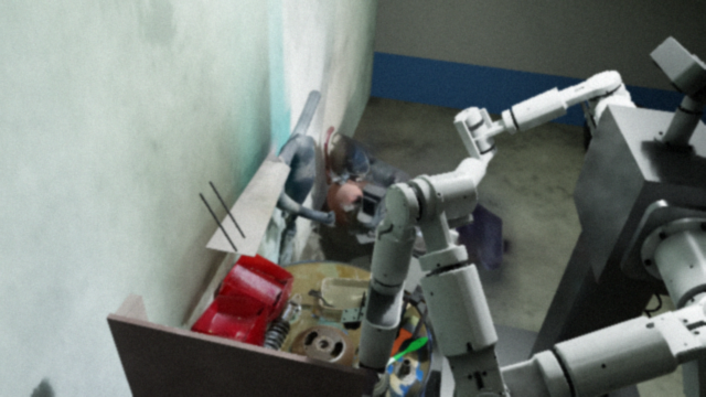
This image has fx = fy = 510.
Q1. If I'm looking through this camera, how far away is the red plastic housing at (239, 278)? [metres]
A1. approx. 1.37 m

Q2. Estimate how far the surface at (519, 379) lies from the coil shock absorber at (279, 331) in the physical scene. [metres]
A2. approx. 0.75 m

Q3. the surface at (249, 239) or the surface at (610, 227) nearer to camera
A3. the surface at (610, 227)

